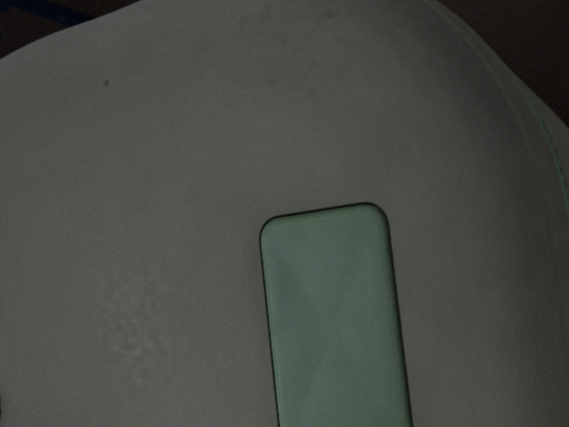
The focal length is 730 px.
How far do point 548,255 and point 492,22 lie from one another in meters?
0.202

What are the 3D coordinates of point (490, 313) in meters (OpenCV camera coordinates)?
(0.035, 0.017, 0.122)

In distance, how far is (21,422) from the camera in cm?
16.8

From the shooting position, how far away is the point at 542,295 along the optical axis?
127mm

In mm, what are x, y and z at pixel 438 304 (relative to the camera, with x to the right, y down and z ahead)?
(26, 15, 123)

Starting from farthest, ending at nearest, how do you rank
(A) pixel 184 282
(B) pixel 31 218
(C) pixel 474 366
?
(B) pixel 31 218
(A) pixel 184 282
(C) pixel 474 366

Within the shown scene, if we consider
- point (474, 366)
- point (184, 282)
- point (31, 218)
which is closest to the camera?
point (474, 366)

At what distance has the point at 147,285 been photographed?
0.151 m

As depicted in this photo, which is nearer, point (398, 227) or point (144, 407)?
point (398, 227)

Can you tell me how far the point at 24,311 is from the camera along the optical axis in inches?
6.65

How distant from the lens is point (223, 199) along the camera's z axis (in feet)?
0.470

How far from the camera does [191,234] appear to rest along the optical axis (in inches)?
5.77

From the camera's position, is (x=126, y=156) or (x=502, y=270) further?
(x=126, y=156)

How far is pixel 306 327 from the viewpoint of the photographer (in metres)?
0.133

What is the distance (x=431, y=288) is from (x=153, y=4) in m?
0.088

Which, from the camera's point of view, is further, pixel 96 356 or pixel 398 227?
pixel 96 356

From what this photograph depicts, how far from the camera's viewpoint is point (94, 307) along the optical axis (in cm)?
15.8

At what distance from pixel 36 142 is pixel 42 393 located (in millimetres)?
58

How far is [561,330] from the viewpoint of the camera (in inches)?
5.06

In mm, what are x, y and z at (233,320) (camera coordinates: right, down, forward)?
(-10, 21, 141)

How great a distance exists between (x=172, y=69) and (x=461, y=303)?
75 millimetres

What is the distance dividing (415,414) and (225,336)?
0.040 m
